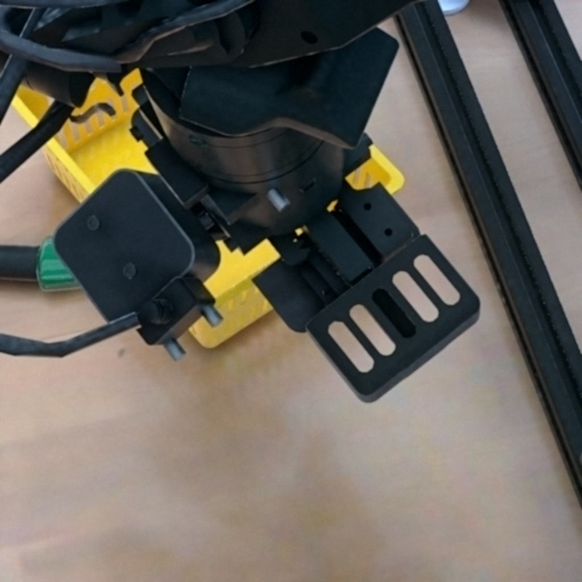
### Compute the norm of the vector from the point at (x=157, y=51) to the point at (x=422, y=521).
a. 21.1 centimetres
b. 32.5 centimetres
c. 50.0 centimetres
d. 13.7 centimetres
b

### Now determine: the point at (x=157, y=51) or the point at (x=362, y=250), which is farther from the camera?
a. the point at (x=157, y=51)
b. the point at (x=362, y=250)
b

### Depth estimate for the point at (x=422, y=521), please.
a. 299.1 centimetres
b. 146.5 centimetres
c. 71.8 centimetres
c

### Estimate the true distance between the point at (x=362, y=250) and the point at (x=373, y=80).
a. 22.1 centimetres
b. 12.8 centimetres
b

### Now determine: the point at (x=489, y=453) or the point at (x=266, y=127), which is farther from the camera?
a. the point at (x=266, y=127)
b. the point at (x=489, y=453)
b

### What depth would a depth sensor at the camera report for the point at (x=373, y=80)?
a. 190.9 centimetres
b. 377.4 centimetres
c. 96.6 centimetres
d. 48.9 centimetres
d

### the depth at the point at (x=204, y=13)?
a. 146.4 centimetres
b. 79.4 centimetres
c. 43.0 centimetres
c

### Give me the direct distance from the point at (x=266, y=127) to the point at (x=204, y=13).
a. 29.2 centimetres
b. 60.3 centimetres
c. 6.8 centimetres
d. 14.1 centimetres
c

